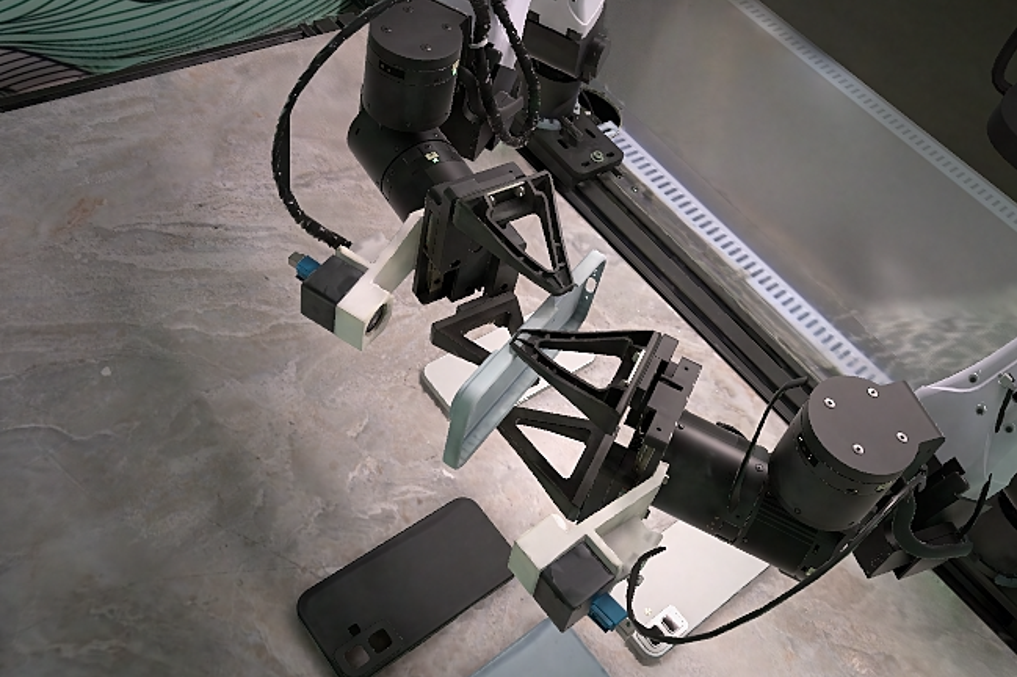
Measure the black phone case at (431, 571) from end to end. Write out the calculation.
Real size ~ 14.8 cm
Edges: (317, 648), (496, 529)
Size in the image = sqrt((496 - 317)**2 + (648 - 529)**2) = 215 px
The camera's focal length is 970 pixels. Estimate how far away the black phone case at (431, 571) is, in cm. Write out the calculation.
Distance = focal length * real size / size in the image = 970 * 14.8 / 215 = 66.8 cm
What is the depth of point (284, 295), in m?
0.83
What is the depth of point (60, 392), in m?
0.72
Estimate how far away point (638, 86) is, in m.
1.16
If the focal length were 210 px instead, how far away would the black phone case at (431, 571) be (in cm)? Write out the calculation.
Distance = focal length * real size / size in the image = 210 * 14.8 / 215 = 14.5 cm
